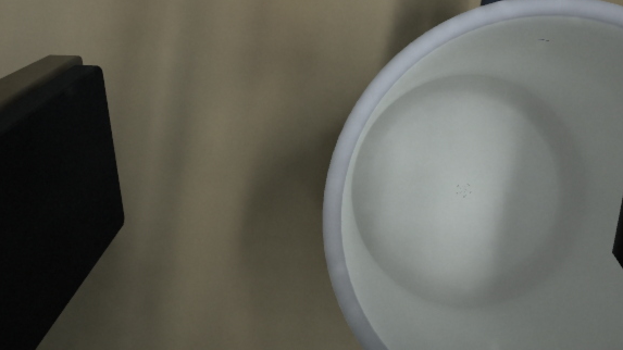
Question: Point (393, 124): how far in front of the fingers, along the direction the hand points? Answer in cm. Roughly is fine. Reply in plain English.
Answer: The forward distance from the fingertips along the gripper's axis to point (393, 124) is 10 cm.

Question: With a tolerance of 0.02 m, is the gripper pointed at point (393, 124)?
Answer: No

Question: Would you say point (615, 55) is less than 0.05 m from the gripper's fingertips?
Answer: No

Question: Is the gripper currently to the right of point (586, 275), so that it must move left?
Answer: No

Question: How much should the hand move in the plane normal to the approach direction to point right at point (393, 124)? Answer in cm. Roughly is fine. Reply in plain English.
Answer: In the gripper frame, pointing the fingers straight at point (393, 124) calls for a shift of 1 cm right and 4 cm down.

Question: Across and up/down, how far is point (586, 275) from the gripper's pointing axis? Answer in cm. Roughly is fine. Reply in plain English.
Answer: The sideways and vertical offset from the gripper's axis to point (586, 275) is 6 cm right and 6 cm down.

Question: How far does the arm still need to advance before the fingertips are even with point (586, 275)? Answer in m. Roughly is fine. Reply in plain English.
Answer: Counting only the direction the gripper points, point (586, 275) is ahead of the jaw tips by 0.06 m.

